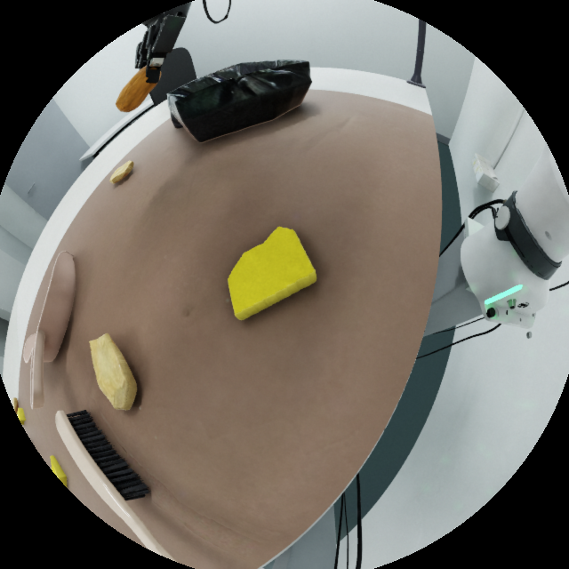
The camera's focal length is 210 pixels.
| more distant: the surface at (228, 420) or the surface at (88, 352) | The surface at (88, 352) |
| deeper object, the surface at (213, 83) vs the beige dustpan @ (55, 312) | The surface at (213, 83) |
| more distant of the black bag lined bin @ (227, 102) / the surface at (159, 443) | The black bag lined bin @ (227, 102) |
| the surface at (504, 307) camera range | 191 mm |
| distance camera to the surface at (159, 286) | 192 mm |
| the surface at (117, 171) z distance from camera | 325 mm |
| distance between the beige dustpan @ (55, 312) and the surface at (88, 352) | 102 mm |
